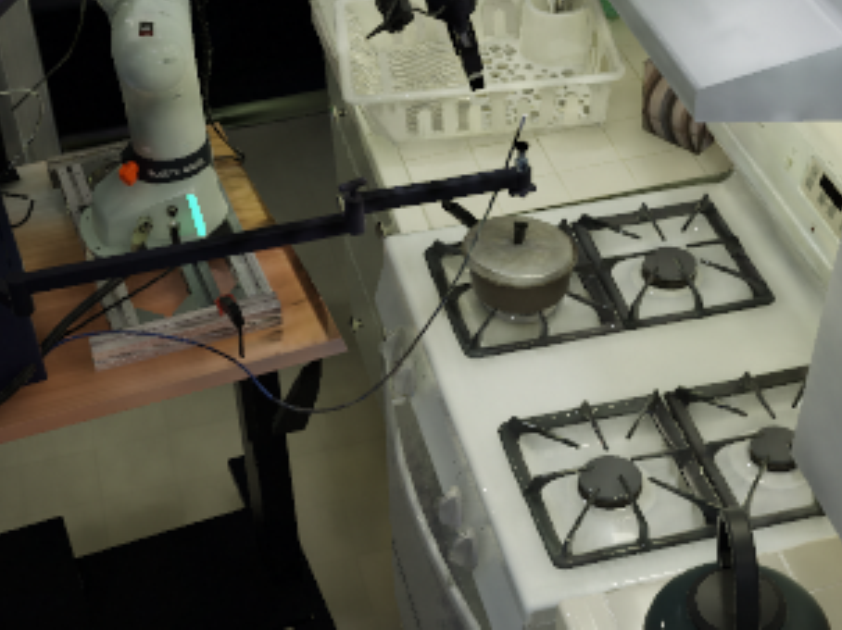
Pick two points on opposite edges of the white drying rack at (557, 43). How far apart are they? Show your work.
Actual size: about 45.1 cm
Edge pixels: (339, 74), (616, 47)
Size in the image = sqrt((616 - 339)^2 + (74 - 47)^2) = 278 px
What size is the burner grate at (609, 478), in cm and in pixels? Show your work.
Actual size: about 22.8 cm
Edge pixels: (522, 498), (694, 459)
Size in the image = sqrt((694 - 522)^2 + (498 - 459)^2) = 176 px
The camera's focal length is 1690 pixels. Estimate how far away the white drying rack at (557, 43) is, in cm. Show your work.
Distance from the camera = focal length * actual size / size in the image = 1690 * 45.1 / 278 = 274.2 cm
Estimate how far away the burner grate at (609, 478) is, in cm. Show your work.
Distance from the camera = focal length * actual size / size in the image = 1690 * 22.8 / 176 = 218.9 cm
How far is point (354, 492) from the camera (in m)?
3.396
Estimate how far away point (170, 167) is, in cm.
247.4
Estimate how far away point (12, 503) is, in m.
3.404
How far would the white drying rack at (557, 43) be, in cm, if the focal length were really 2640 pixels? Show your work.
Distance from the camera = focal length * actual size / size in the image = 2640 * 45.1 / 278 = 428.3 cm
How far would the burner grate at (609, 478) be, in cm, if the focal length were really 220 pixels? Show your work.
Distance from the camera = focal length * actual size / size in the image = 220 * 22.8 / 176 = 28.5 cm
